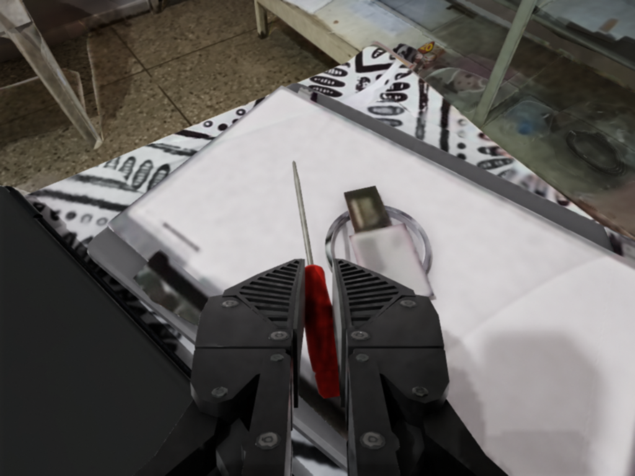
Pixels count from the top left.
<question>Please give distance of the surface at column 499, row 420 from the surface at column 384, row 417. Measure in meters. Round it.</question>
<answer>0.16</answer>
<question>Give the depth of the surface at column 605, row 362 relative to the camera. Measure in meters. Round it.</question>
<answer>0.22</answer>
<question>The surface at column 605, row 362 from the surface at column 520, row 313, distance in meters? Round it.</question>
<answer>0.05</answer>
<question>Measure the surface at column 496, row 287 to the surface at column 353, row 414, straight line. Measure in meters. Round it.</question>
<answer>0.20</answer>
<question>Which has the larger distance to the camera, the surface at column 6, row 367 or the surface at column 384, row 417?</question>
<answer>surface at column 6, row 367</answer>
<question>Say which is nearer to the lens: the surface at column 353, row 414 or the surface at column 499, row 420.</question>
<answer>surface at column 353, row 414</answer>
